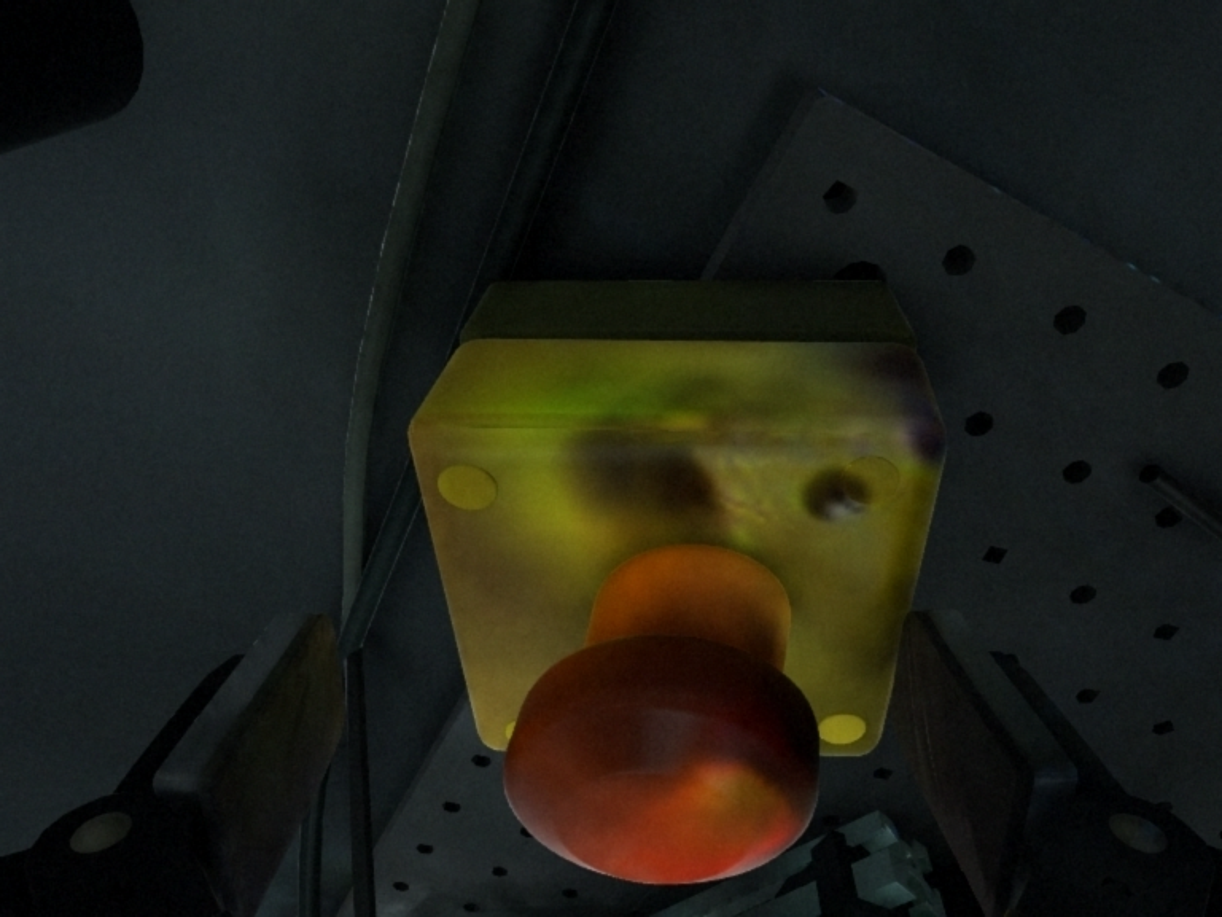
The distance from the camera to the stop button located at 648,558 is 11 centimetres.
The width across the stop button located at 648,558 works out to 7 centimetres.
